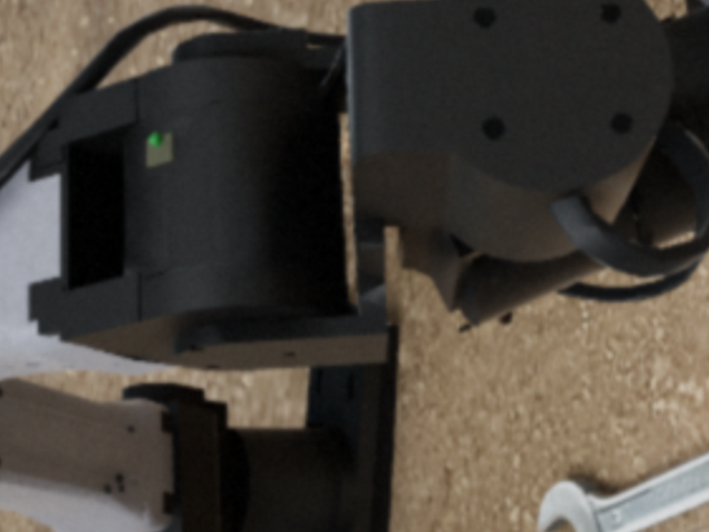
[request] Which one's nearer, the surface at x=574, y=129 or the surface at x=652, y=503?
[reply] surface at x=574, y=129
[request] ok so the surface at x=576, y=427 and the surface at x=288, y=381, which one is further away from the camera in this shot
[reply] surface at x=288, y=381
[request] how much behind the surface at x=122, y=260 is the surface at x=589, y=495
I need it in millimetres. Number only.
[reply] 270
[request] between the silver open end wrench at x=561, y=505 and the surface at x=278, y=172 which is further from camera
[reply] silver open end wrench at x=561, y=505
